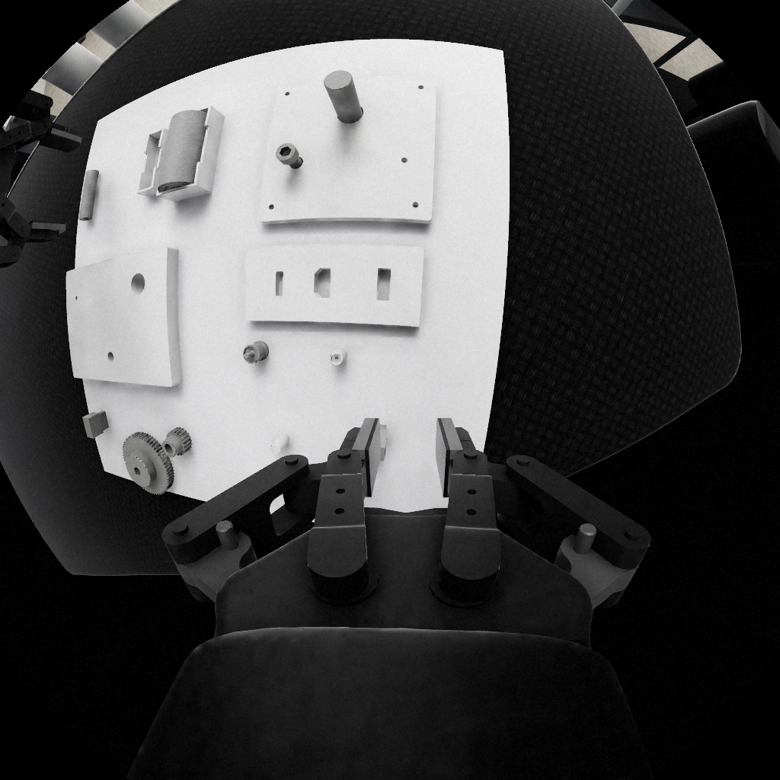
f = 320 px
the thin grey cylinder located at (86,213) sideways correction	left: 28.7 centimeters
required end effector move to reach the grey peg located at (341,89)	left: 3.5 centimeters; up: 18.4 centimeters; forward: 1.4 centimeters
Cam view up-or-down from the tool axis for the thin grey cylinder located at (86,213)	up
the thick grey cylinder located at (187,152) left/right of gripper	left
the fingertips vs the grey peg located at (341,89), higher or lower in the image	lower
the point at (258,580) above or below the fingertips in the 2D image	below
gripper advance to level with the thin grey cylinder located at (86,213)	5.0 centimeters
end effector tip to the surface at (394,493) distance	9.7 centimeters
